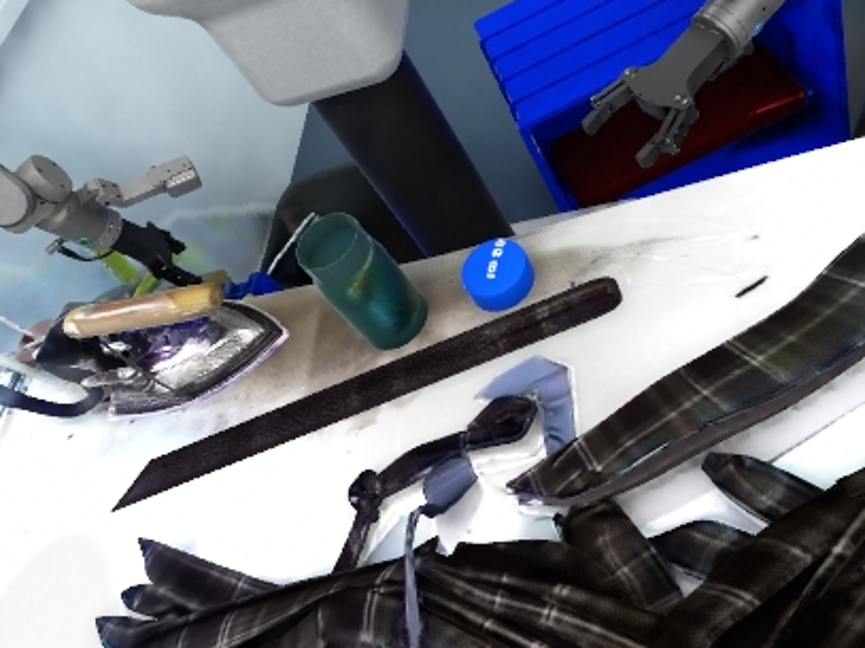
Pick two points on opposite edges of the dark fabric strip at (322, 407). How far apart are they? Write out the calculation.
Physical size ≈ 55.9 cm
Opposite edges: (129, 485), (619, 289)
Apparent size = √((619 − 129)² + (485 − 289)²) = 528 px
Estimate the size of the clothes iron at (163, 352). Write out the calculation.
Physical size ≈ 27.2 cm
Opposite edges: (42, 369), (286, 336)
Apparent size = √((286 − 42)² + (369 − 336)²) = 246 px
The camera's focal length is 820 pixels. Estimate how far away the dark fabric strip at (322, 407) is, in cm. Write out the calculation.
Distance from the camera = focal length × physical size / apparent size = 820 × 55.9 / 528 = 86.8 cm
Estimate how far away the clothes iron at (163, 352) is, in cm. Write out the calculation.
Distance from the camera = focal length × physical size / apparent size = 820 × 27.2 / 246 = 90.7 cm
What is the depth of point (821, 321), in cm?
66.9
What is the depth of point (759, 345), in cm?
67.1
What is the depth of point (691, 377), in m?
0.669
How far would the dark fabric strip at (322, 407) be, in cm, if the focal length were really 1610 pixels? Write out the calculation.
Distance from the camera = focal length × physical size / apparent size = 1610 × 55.9 / 528 = 170.5 cm
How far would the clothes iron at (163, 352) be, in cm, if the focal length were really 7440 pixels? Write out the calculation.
Distance from the camera = focal length × physical size / apparent size = 7440 × 27.2 / 246 = 822.6 cm
